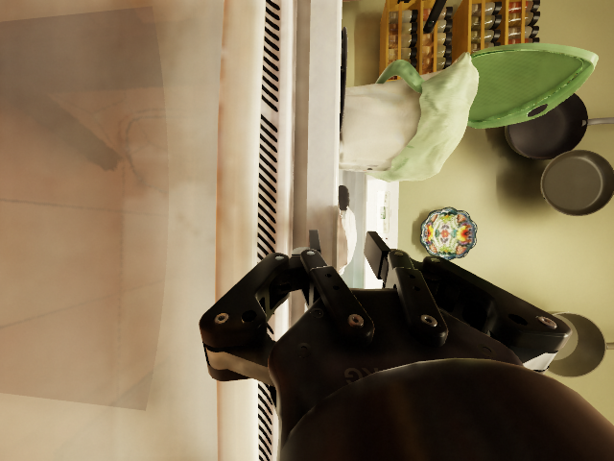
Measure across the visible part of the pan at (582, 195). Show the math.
Physical span ~ 23.0 cm
Edge pixels: (577, 149), (577, 216)
Apparent span = 216 - 149 = 67 px
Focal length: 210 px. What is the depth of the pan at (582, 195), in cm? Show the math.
Distance from the camera = focal length * physical span / apparent span = 210 * 23.0 / 67 = 72.1 cm
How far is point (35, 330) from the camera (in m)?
0.25
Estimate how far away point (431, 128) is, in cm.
35.0
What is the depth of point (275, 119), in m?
0.22
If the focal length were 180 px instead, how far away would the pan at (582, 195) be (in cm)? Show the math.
Distance from the camera = focal length * physical span / apparent span = 180 * 23.0 / 67 = 61.8 cm
